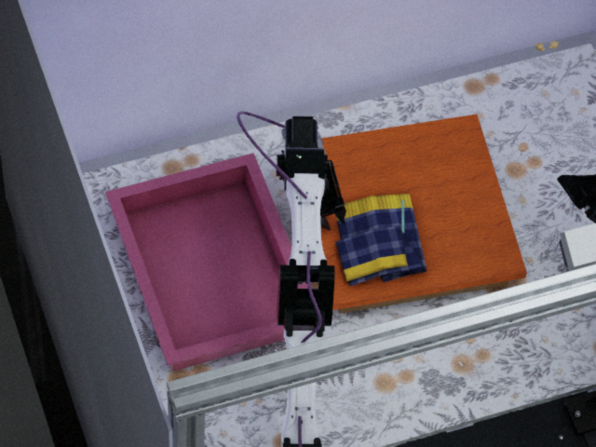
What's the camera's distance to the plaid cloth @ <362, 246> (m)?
approx. 4.18 m
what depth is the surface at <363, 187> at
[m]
approx. 4.28 m
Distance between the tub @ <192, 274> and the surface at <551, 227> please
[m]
approx. 0.68 m
